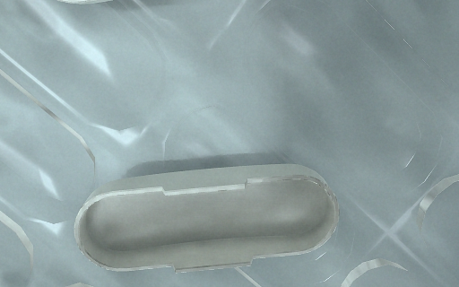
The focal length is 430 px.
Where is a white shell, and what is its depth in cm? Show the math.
Location: (150, 209)
Edge pixels: (74, 232), (338, 206)
Size in the image = sqrt((338 - 74)^2 + (232 - 206)^2) = 265 px
Actual size: about 7.0 cm
Depth = focal length * actual size / size in the image = 430 * 7.0 / 265 = 11.4 cm
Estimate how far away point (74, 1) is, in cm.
9.3
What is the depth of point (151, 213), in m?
0.119
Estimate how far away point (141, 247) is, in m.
0.121
